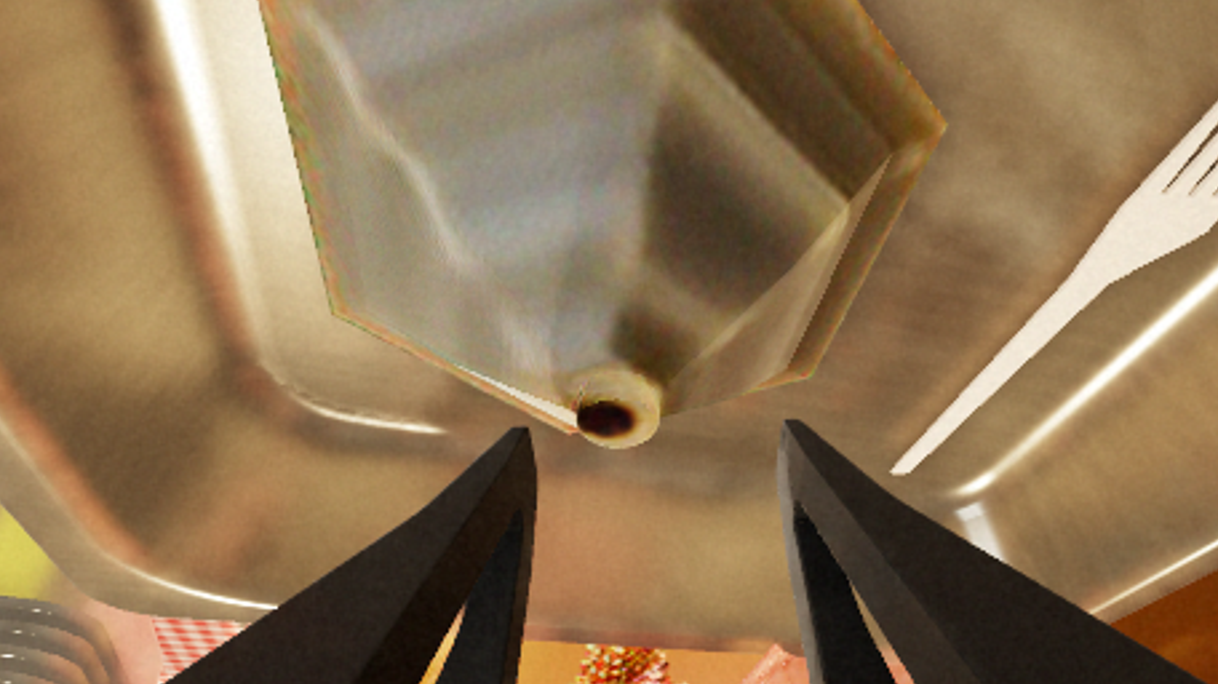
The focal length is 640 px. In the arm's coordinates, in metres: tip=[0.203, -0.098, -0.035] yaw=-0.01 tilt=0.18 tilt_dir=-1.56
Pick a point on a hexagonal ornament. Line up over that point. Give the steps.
Hexagonal ornament: at (575, 12)
Where the gripper would land: (656, 421)
Error right in the image ≈ -0.012 m
Error up in the image ≈ 0.057 m
Image right, in the arm's axes = (cos(yaw), sin(yaw)) = (cos(-0.01), sin(-0.01)) = (1.000, -0.010)
Image up, in the arm's axes = (-sin(yaw), cos(yaw)) = (0.010, 1.000)
Move = error right × image right + error up × image up = -0.012 × (1.000, -0.010) + 0.057 × (0.010, 1.000) = (-0.011, 0.057) m
Goal = tip + move = (0.203, -0.098) + (-0.011, 0.057) = (0.192, -0.041) m
Length of the move = √((-0.011)² + 0.057²) = 0.058 m
Lined up before moving (within 0.02 m)? 0.058 ≥ 0.02, so no
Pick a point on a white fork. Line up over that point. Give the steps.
White fork: at (1171, 217)
Where the gripper would land: (656, 421)
Error right in the image ≈ 0.135 m
Error up in the image ≈ 0.003 m
Image right, in the arm's axes = (cos(yaw), sin(yaw)) = (cos(-0.01), sin(-0.01)) = (1.000, -0.010)
Image up, in the arm's axes = (-sin(yaw), cos(yaw)) = (0.010, 1.000)
Move = error right × image right + error up × image up = 0.135 × (1.000, -0.010) + 0.003 × (0.010, 1.000) = (0.135, 0.002) m
Goal = tip + move = (0.203, -0.098) + (0.135, 0.002) = (0.338, -0.096) m
Length of the move = √(0.135² + 0.002²) = 0.135 m
Lined up before moving (within 0.02 m)? 0.135 ≥ 0.02, so no
